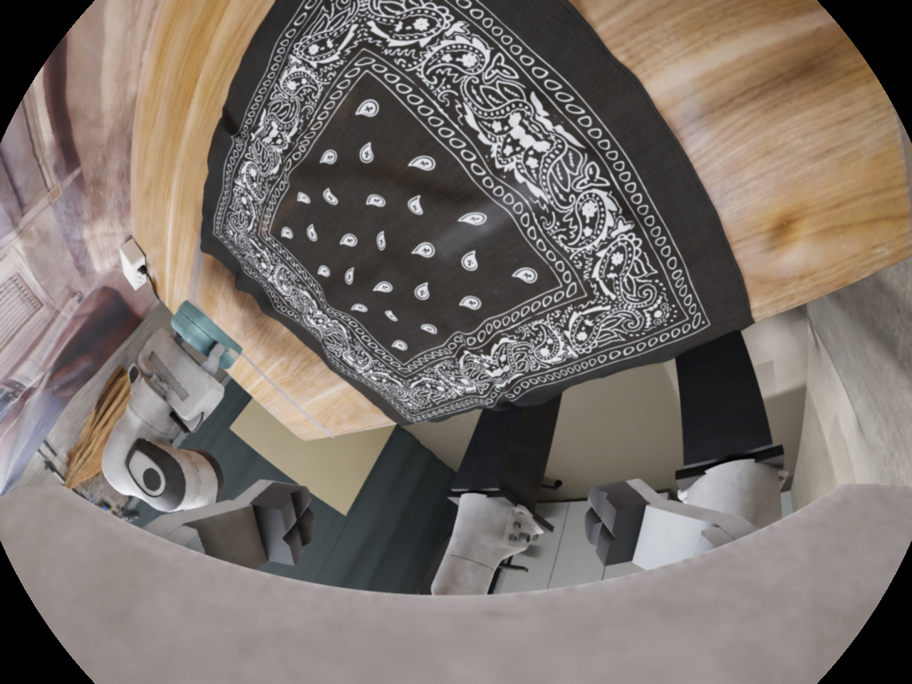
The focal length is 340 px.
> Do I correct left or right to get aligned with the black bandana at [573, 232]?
Looks like right.
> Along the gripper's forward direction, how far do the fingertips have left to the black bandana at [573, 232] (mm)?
About 160 millimeters.
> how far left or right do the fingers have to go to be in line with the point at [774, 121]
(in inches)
From here, 8.7 inches right.
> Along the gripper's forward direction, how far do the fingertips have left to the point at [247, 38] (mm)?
It's 132 millimeters.
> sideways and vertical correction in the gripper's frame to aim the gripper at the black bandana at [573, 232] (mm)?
The gripper should go 92 millimeters right and 122 millimeters up.
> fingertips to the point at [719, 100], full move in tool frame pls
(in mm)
In the end effector's frame, the offset from the fingertips to the point at [719, 100] is 178 millimeters right, 205 millimeters up and 63 millimeters forward.
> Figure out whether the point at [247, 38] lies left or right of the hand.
Left, as far as I can tell.
